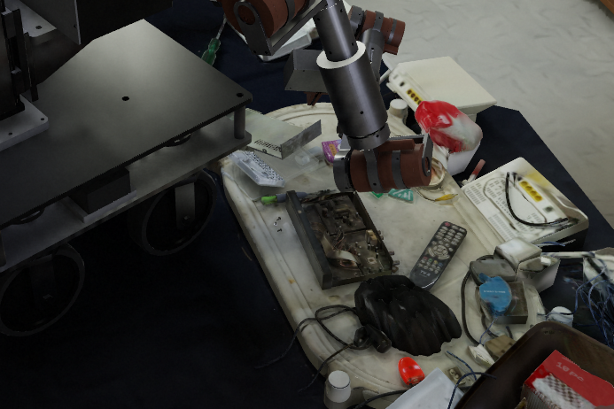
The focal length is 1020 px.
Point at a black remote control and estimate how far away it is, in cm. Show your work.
Pixel: (424, 276)
Endpoints: (426, 247), (449, 262)
Size in pixels = sqrt((449 - 426)^2 + (262 - 247)^2) = 27 px
Physical size ≈ 5.5 cm
Depth = focal length * physical size / size in pixels = 1020 * 5.5 / 27 = 207.8 cm
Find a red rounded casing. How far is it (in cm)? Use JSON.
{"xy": [410, 368], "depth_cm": 175.0}
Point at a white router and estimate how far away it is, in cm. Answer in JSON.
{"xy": [542, 200], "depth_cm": 205.8}
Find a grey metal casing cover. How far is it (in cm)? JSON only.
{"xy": [286, 135], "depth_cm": 221.0}
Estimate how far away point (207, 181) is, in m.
1.940
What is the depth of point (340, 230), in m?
2.012
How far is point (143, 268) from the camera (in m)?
1.982
